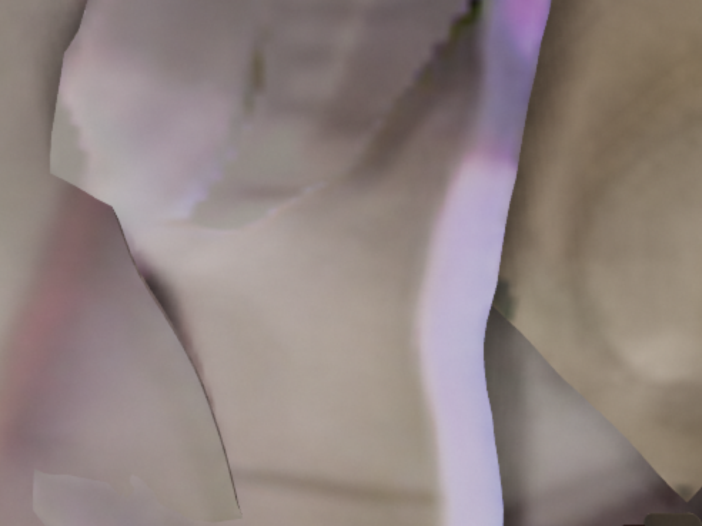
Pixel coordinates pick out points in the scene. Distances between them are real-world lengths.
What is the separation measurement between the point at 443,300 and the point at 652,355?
0.078 feet

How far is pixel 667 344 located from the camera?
0.17 meters

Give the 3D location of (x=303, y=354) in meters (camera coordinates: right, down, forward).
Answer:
(-0.005, 0.010, 0.173)

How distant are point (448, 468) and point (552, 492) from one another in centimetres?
2.1

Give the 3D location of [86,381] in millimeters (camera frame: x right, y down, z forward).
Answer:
(-28, 13, 175)

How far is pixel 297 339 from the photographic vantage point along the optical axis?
17.2 centimetres

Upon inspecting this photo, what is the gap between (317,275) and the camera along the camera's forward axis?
0.17 metres

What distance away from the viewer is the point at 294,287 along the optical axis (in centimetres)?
16.8

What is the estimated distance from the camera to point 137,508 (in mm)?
185

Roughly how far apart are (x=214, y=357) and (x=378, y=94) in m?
0.04

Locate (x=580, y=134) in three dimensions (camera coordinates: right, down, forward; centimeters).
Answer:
(2.2, -1.3, 16.4)

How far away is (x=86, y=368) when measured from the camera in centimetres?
17.3

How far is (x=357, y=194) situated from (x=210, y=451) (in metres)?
0.04

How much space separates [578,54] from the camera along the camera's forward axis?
163 millimetres

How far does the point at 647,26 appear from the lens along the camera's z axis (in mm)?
161

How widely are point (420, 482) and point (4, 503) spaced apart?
4.8cm

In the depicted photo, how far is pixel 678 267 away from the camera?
16.7 cm
